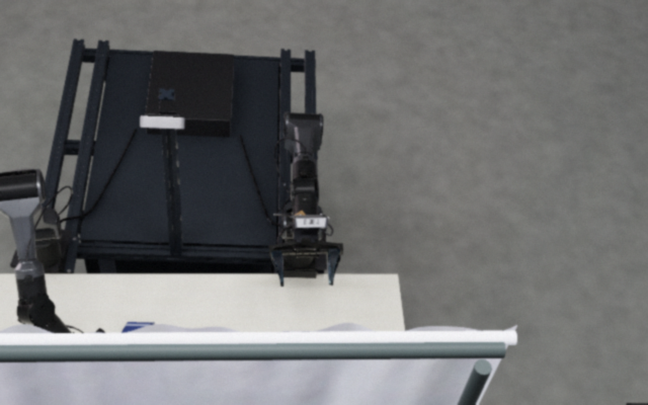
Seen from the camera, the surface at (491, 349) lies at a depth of 3.9 feet.
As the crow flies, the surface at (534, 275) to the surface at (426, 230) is 1.3 feet.
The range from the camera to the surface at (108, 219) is 8.1 feet.
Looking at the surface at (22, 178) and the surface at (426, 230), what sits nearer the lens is the surface at (22, 178).
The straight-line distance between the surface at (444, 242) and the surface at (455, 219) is 0.4 feet.
